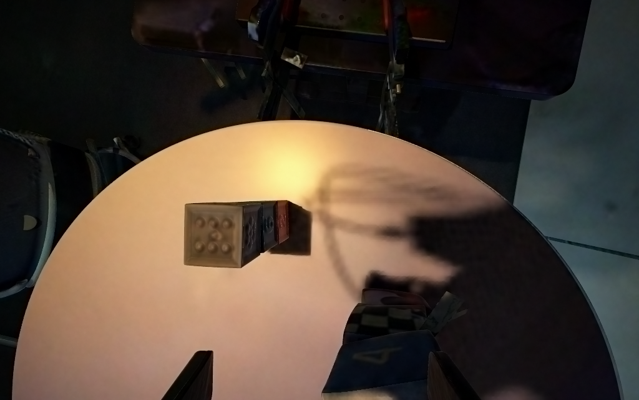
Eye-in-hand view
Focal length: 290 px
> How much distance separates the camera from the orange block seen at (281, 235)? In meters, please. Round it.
0.38 meters
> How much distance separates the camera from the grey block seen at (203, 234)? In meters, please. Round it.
0.26 meters
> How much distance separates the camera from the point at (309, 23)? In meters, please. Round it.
0.40 meters
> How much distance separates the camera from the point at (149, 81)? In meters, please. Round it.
1.57 meters
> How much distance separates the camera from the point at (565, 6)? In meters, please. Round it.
0.39 meters
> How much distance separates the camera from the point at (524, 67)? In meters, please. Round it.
0.39 meters
